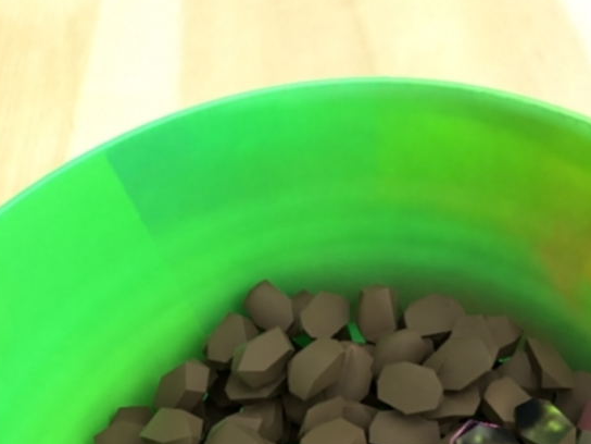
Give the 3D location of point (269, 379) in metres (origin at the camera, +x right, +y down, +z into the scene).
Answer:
(-0.004, 0.024, 0.115)

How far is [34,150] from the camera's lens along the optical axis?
0.19 meters

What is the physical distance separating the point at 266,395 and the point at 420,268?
0.114 ft

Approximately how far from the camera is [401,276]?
0.428 feet

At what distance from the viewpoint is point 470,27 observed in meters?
0.20

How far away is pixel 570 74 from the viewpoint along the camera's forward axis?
178 mm

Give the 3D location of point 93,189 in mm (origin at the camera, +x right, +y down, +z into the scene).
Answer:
(-29, -5, 110)

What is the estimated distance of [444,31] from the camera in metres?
0.20

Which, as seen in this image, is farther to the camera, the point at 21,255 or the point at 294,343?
the point at 294,343

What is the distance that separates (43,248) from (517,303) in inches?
2.96

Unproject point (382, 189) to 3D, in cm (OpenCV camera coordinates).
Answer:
(1.4, -0.5, 12.0)

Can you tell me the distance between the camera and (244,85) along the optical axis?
193mm

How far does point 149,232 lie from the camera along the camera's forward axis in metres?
0.12

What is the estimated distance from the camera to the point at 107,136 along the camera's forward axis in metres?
0.19

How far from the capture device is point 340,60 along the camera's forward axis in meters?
0.19

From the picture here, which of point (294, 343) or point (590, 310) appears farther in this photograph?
point (294, 343)

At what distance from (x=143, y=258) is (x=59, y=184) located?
0.71 inches

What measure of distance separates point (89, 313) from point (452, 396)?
5.7 cm

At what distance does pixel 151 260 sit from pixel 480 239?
53 mm

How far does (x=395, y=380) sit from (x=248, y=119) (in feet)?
0.15
